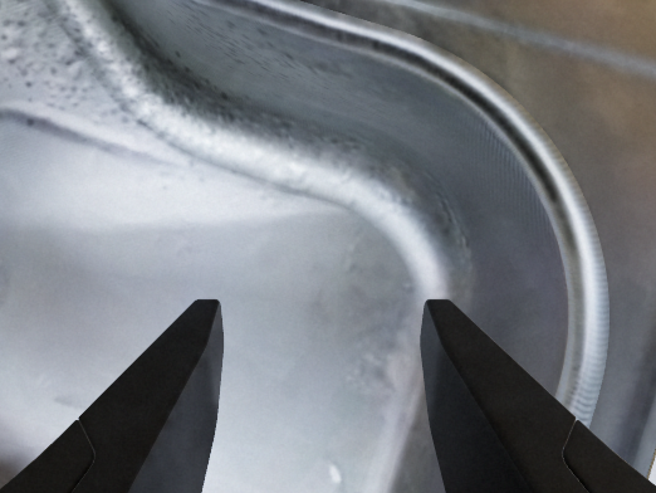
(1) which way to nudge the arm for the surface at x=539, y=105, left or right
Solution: Right.
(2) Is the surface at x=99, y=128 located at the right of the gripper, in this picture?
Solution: No.
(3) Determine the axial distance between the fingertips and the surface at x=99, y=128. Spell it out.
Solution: Two hundred ninety-five millimetres.
